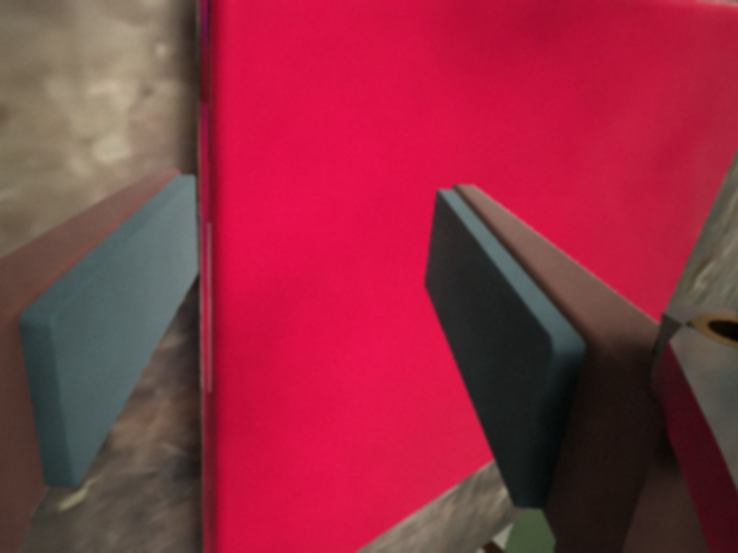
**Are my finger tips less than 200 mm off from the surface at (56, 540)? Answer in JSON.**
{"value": true}

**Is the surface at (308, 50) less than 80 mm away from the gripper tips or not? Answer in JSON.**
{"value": true}

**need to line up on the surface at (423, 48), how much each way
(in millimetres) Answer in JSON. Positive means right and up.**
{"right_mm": 29, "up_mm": 32}

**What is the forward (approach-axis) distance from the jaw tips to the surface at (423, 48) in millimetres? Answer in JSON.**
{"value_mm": 64}

